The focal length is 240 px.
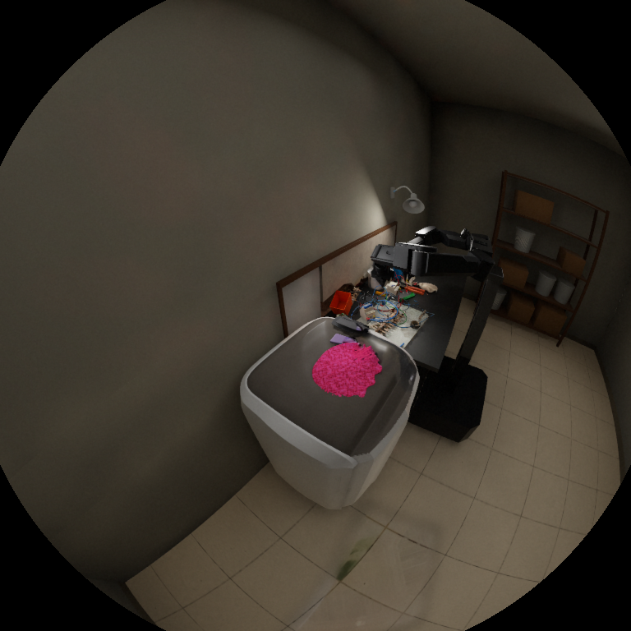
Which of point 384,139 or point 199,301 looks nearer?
point 199,301

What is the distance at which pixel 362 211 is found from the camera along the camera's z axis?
1.34m

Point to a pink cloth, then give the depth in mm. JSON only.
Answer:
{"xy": [354, 368], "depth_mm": 786}

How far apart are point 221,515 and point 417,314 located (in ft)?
5.72

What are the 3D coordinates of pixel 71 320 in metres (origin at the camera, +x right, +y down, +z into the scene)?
(-0.596, 0.013, 0.369)

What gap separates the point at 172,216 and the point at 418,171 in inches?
94.61

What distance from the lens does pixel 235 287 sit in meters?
0.80

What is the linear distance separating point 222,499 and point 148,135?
5.663 ft

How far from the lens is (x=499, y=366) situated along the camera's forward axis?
1.91m

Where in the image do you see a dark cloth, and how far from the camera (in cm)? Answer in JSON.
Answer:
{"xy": [340, 320], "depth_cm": 102.3}

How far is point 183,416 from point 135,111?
0.98 meters

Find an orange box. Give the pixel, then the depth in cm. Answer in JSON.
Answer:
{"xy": [344, 297], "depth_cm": 135.3}

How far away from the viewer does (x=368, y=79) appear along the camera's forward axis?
2.981 ft

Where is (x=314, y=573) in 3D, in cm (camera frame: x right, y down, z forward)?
(-0.7, 141.4, 77.3)

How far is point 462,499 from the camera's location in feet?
3.35

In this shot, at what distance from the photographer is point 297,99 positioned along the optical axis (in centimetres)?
66.5

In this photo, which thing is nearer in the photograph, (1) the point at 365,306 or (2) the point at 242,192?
(2) the point at 242,192

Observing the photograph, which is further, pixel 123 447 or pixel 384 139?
pixel 384 139

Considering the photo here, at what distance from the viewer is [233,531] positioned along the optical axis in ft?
3.19

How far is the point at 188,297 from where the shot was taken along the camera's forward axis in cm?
65.6
